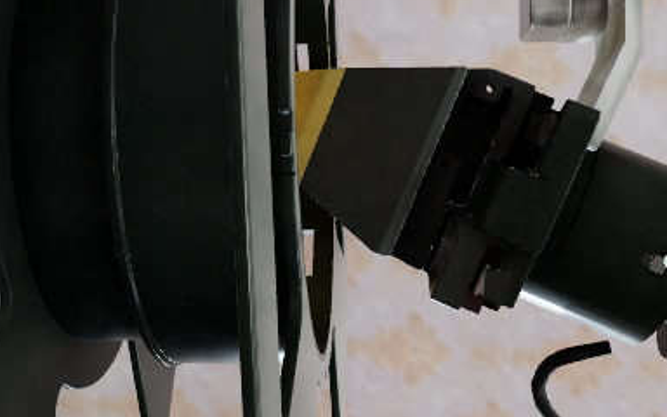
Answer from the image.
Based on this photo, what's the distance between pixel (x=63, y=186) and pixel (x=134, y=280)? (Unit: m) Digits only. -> 0.026
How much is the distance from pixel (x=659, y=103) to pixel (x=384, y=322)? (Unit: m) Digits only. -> 0.245
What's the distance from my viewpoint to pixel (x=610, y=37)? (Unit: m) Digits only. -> 0.318
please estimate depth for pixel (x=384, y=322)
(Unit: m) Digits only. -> 0.739
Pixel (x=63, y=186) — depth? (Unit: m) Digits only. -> 0.218
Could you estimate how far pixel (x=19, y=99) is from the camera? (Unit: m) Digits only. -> 0.217
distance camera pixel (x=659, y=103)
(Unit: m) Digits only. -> 0.662
